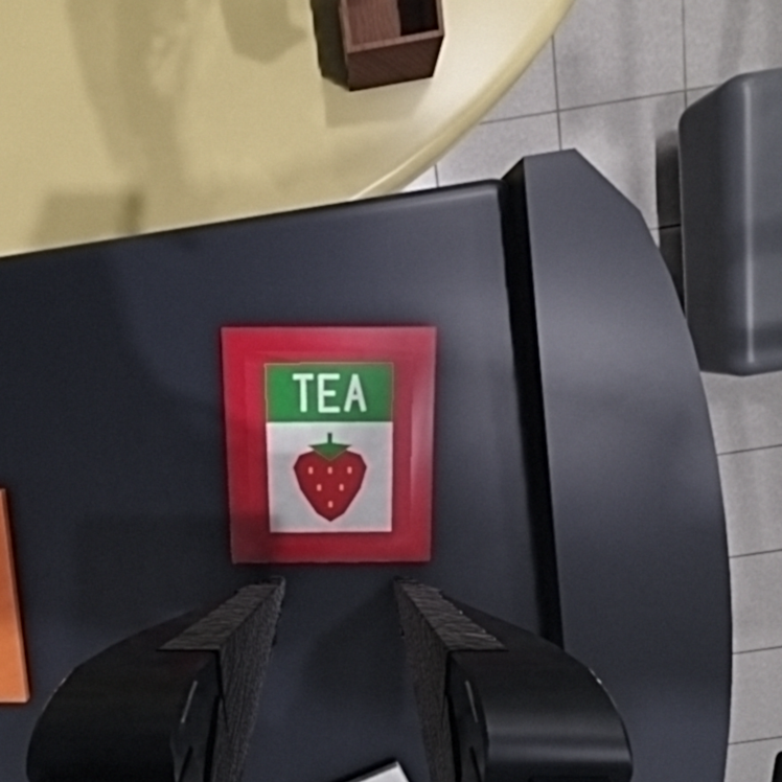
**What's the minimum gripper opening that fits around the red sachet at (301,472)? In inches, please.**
roughly 2.5 in

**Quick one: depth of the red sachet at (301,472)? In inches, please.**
roughly 5.3 in

